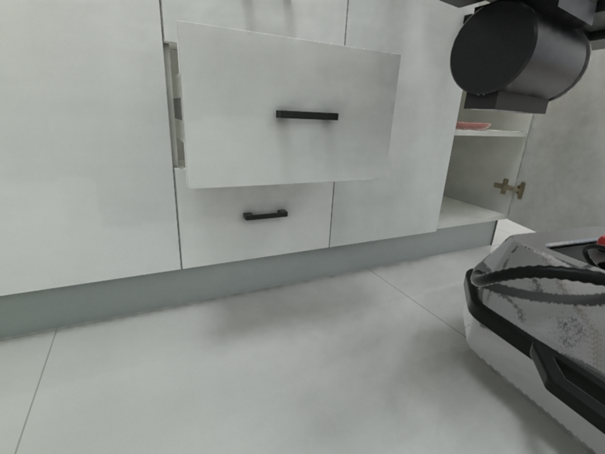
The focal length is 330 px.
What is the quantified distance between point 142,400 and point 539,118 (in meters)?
1.338

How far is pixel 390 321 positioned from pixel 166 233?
538 mm

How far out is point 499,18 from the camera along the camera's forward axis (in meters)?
0.415

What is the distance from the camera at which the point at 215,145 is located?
0.498 meters

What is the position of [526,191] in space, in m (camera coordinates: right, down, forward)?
(0.771, -0.123, 1.144)

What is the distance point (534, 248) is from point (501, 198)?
79.4cm

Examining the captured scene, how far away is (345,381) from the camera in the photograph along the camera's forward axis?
1.952ft

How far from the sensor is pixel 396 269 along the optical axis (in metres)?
1.043

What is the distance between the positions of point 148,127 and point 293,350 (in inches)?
20.19

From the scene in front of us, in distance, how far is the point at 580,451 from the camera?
0.489 meters

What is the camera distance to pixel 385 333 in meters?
0.734

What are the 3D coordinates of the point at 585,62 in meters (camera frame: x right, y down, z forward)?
(0.419, -0.244, 0.492)

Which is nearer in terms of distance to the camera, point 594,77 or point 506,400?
point 506,400

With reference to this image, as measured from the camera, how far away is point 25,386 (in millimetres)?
553

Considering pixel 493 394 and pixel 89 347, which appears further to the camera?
pixel 89 347

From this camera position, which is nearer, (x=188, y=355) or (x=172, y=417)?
(x=172, y=417)

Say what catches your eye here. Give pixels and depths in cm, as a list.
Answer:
- drawer (274, 133): 53.1 cm

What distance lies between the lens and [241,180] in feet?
1.743
